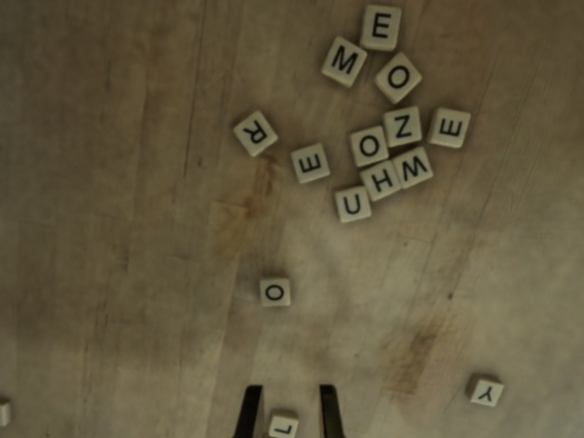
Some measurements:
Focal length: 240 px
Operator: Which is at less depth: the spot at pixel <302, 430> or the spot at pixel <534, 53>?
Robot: The spot at pixel <534, 53>.
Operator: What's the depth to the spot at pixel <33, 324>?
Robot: Roughly 17.5 centimetres.
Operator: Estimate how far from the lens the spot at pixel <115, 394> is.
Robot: Roughly 18.3 centimetres.
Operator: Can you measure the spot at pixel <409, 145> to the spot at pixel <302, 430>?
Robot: Roughly 21.4 centimetres.
